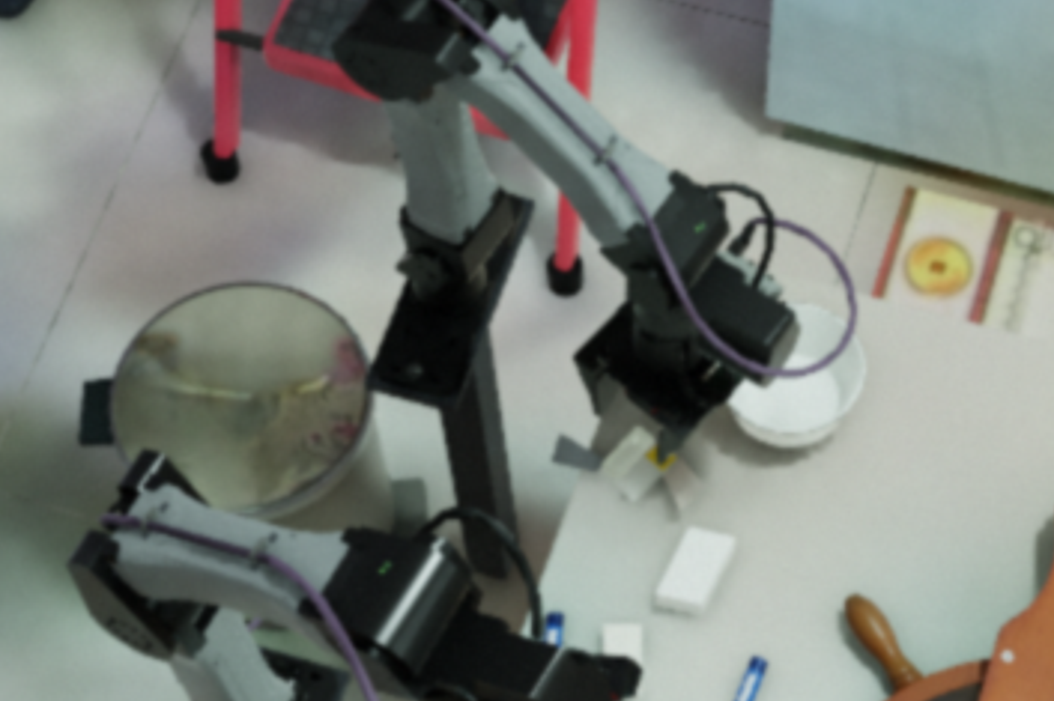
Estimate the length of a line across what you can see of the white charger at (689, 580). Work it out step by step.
Real span ~ 7.0 cm
Edge pixels: (674, 611), (713, 534)
Apparent span = sqrt((713 - 674)**2 + (611 - 534)**2) = 86 px
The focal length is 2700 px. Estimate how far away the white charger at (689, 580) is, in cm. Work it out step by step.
Depth = focal length * real span / apparent span = 2700 * 7.0 / 86 = 219.8 cm
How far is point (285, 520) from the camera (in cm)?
256.0
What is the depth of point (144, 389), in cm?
257.5
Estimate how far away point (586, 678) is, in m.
1.59
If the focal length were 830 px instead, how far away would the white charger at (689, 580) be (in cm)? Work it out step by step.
Depth = focal length * real span / apparent span = 830 * 7.0 / 86 = 67.6 cm
